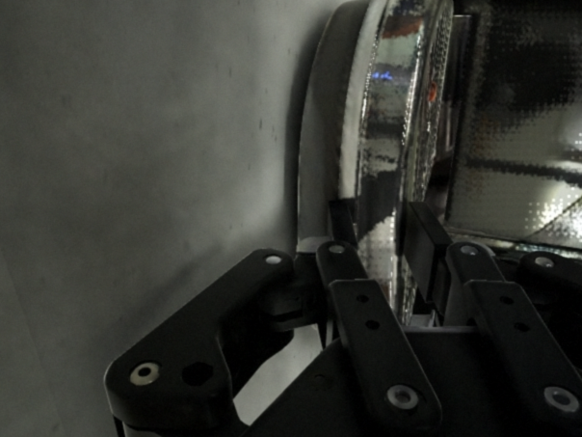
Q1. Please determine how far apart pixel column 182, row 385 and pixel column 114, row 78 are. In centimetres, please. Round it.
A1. About 6 cm.

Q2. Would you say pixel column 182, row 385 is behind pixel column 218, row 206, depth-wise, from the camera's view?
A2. No.

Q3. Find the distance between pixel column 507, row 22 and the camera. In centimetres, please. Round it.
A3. About 26 cm.

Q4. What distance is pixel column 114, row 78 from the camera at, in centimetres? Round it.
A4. About 9 cm.

